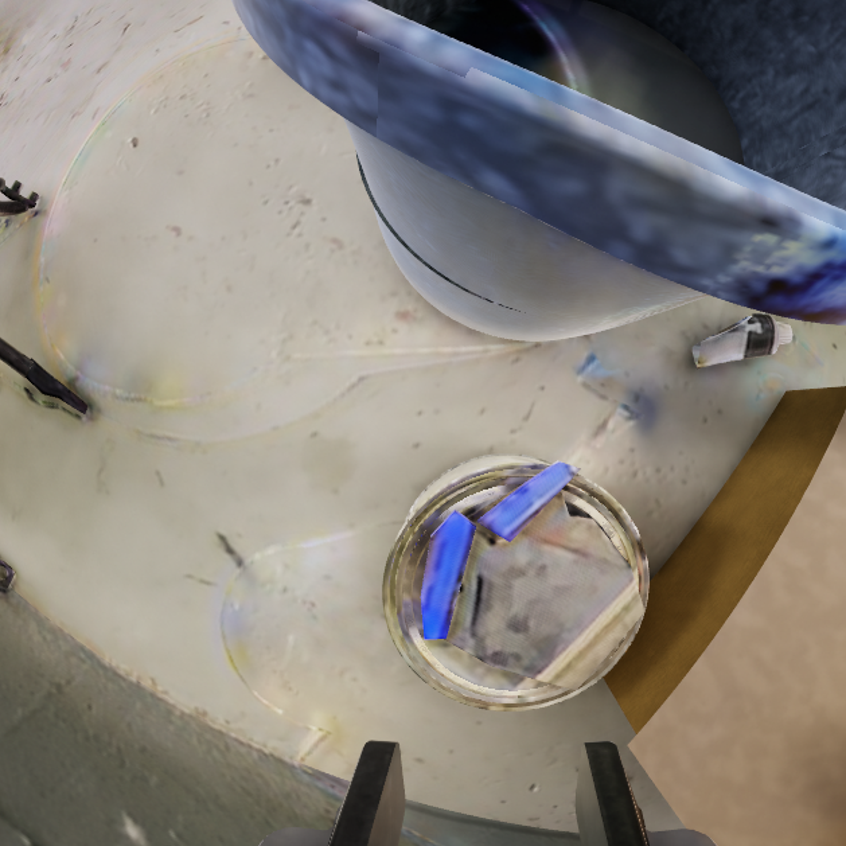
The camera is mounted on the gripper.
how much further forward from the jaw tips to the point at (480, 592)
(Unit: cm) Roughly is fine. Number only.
17
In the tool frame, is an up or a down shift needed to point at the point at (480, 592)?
down
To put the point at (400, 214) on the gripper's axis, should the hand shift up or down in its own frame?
up
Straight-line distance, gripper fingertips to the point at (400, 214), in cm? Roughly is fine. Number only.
19
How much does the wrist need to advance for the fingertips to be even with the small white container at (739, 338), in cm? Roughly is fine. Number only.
25
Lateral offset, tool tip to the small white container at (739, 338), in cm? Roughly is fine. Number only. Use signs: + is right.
19
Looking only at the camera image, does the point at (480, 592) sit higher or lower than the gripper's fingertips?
higher
